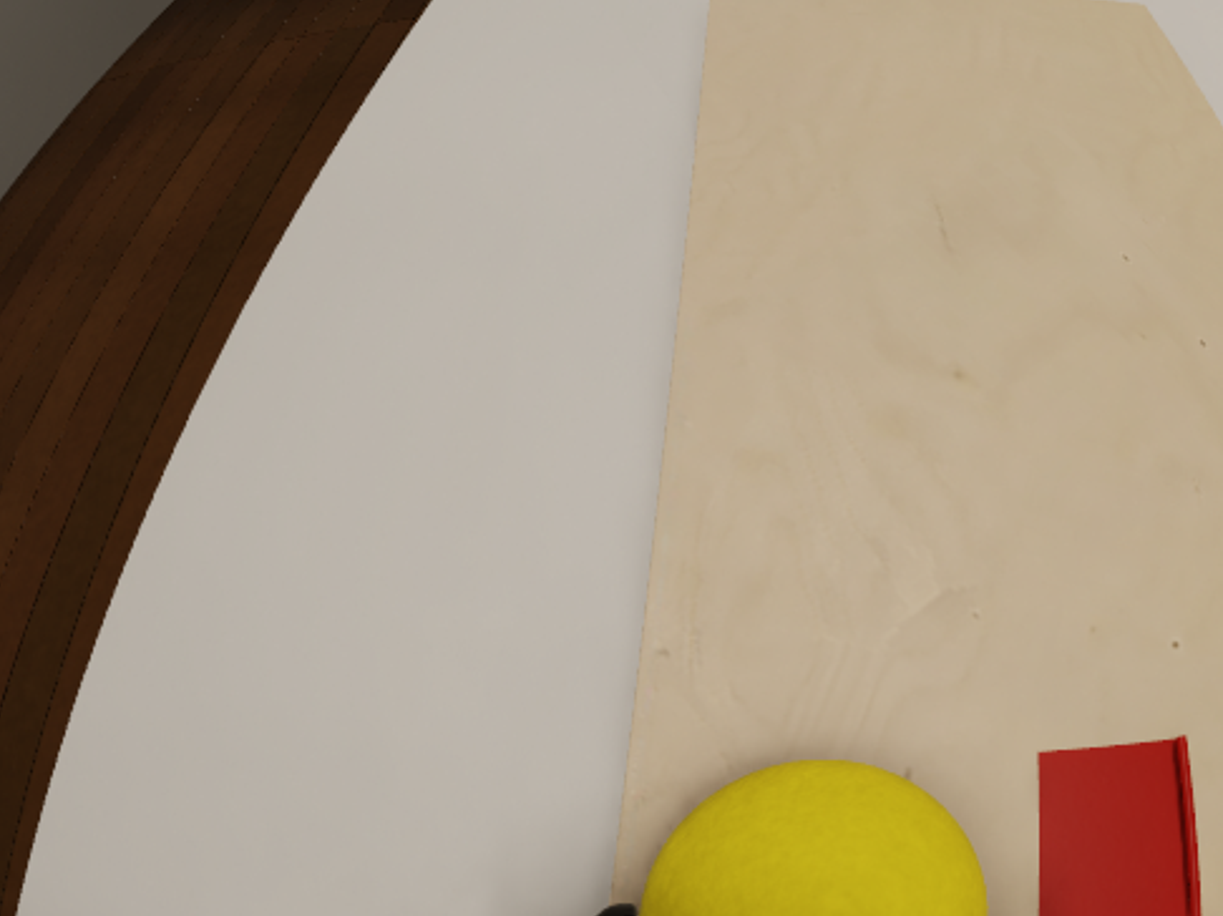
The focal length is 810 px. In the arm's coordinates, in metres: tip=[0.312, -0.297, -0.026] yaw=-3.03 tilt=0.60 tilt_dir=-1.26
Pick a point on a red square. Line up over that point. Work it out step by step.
Red square: pixel (1146, 831)
Where the gripper would land: (710, 907)
Gap right in the image ≈ 0.110 m
Gap up in the image ≈ 0.003 m
Image right, in the arm's axes = (cos(yaw), sin(yaw)) = (cos(-3.03), sin(-3.03)) = (-0.994, -0.111)
Image up, in the arm's axes = (-sin(yaw), cos(yaw)) = (0.111, -0.994)
Move = gap right × image right + gap up × image up = 0.110 × (-0.994, -0.111) + 0.003 × (0.111, -0.994) = (-0.109, -0.015) m
Goal = tip + move = (0.312, -0.297) + (-0.109, -0.015) = (0.203, -0.312) m
Distance to move = √((-0.109)² + (-0.015)²) = 0.110 m
Lined up already (within 0.02 m)? 0.110 ≥ 0.02, so no
